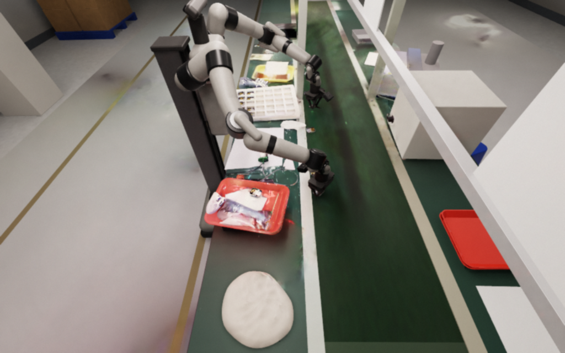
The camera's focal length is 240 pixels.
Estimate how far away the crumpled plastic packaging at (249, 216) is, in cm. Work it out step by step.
Actual size: about 19.3 cm
Opposite edges: (221, 208), (269, 222)
Size in pixels = sqrt((269 - 221)^2 + (222 - 208)^2) = 50 px
Depth = focal length * actual size / size in pixels = 240 * 19.3 / 50 = 92.6 cm
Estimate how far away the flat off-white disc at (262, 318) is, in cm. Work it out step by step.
Actual size: about 22.2 cm
Opposite edges: (232, 282), (280, 339)
Size in pixels = sqrt((280 - 232)^2 + (339 - 282)^2) = 75 px
Depth = focal length * actual size / size in pixels = 240 * 22.2 / 75 = 71.0 cm
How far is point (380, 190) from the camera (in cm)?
106.5
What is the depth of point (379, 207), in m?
1.006
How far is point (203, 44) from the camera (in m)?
0.946
